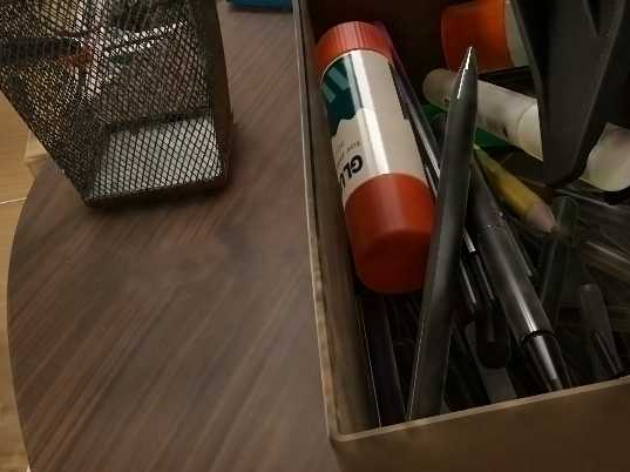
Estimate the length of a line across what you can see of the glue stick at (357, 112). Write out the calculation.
Physical size ≈ 2.6 cm
Edges: (327, 121), (403, 100)
Size in pixels = sqrt((403 - 327)^2 + (121 - 100)^2) = 79 px
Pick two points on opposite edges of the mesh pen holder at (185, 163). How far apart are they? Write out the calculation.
Physical size ≈ 9.6 cm
Edges: (10, 103), (229, 103)
Size in pixels = 229 - 10 = 219 px
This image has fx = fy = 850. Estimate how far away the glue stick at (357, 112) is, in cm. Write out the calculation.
Depth = focal length * physical size / size in pixels = 850 * 2.6 / 79 = 28.0 cm
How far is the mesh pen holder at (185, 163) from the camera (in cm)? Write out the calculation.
Depth = focal length * physical size / size in pixels = 850 * 9.6 / 219 = 37.3 cm
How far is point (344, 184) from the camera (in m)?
0.256
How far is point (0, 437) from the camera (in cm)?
158.1
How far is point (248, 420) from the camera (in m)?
0.283
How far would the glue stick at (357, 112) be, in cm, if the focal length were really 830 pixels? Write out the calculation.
Depth = focal length * physical size / size in pixels = 830 * 2.6 / 79 = 27.3 cm
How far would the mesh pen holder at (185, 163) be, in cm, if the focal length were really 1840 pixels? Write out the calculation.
Depth = focal length * physical size / size in pixels = 1840 * 9.6 / 219 = 80.7 cm
